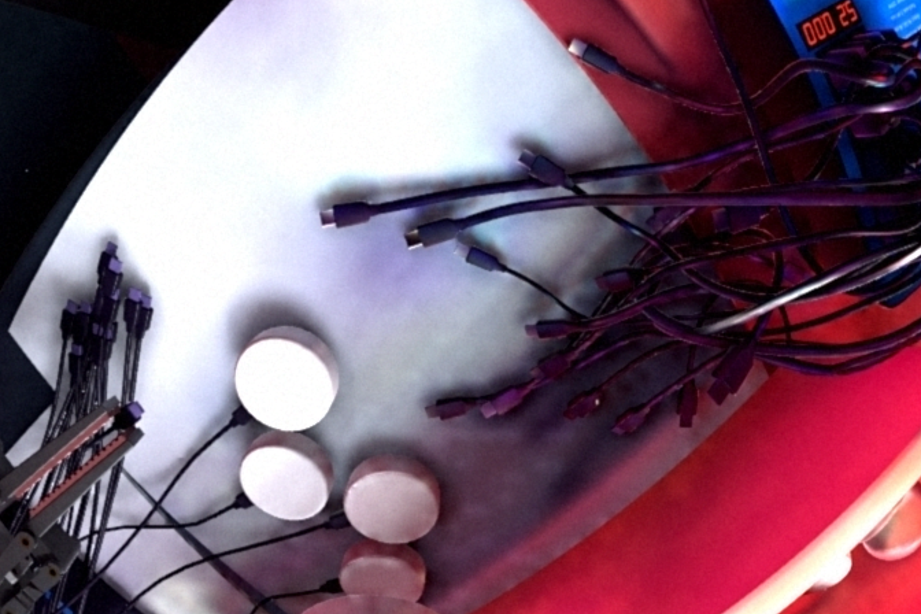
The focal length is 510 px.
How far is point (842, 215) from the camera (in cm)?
16.0
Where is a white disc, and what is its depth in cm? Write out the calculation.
Location: (394, 507)
Edge pixels: (344, 498), (439, 498)
Size in the image = 439 − 344 = 95 px
Real size ≈ 4.8 cm
Depth = focal length × real size / size in the image = 510 × 4.8 / 95 = 25.8 cm
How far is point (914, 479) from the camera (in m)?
0.102
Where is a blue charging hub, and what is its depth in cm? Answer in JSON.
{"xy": [899, 71], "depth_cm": 9.4}
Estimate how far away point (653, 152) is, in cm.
19.7
